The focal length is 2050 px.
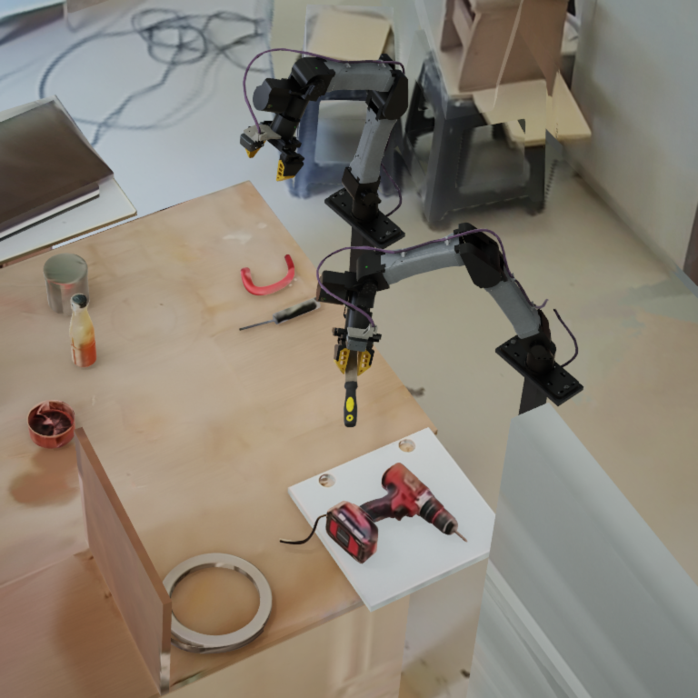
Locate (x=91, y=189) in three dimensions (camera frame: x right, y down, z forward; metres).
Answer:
(-0.632, -0.391, 5.025)

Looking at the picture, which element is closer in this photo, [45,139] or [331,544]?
[331,544]

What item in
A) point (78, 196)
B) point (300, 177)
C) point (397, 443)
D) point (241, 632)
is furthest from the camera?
point (300, 177)

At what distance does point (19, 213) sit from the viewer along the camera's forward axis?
16.313 ft

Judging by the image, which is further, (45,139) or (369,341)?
(45,139)

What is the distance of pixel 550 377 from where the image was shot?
4.668 meters

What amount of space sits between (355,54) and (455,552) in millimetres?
1981

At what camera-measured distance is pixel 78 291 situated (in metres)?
4.694

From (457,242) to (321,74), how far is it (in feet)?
1.632

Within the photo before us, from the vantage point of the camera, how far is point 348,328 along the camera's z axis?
4447 millimetres

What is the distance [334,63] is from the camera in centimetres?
458.4

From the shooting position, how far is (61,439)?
4.472 meters

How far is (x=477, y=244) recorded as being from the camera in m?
4.440

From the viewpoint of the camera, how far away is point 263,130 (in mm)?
4546

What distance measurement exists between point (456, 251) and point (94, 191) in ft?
3.610

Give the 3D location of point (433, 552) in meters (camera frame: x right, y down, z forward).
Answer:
(0.177, 0.429, 4.323)

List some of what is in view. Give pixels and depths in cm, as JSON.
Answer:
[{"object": "round red container", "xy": [50, 431], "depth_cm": 450.1}, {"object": "bottle", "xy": [84, 339], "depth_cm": 456.4}, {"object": "grey metal cylinder", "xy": [73, 278], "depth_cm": 467.5}, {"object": "screwdriver", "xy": [313, 303], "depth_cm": 477.2}, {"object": "hand file", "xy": [351, 371], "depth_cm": 450.8}, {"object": "red cordless drill", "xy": [350, 529], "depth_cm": 424.8}]

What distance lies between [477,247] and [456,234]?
65 mm
